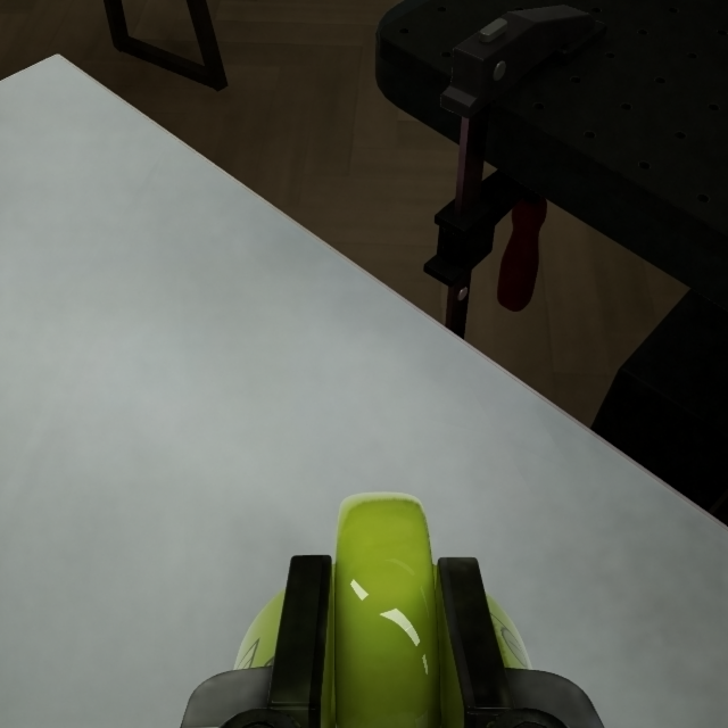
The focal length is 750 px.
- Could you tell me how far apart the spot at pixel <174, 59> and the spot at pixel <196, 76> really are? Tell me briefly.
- Somewhere around 70 mm.
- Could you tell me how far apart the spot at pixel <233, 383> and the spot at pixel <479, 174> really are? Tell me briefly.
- Somewhere around 168 mm.
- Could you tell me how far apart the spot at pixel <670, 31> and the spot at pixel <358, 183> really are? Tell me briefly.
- Somewhere around 1125 mm.
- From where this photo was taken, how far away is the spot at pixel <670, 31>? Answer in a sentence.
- The spot at pixel <670, 31> sits about 402 mm away.
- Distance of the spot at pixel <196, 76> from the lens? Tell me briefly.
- 1685 mm or so.
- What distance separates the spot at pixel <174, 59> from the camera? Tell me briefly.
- Around 1700 mm.
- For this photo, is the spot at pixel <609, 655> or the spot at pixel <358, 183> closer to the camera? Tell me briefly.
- Looks like the spot at pixel <609, 655>.
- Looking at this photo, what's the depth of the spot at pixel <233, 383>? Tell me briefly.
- 347 mm.
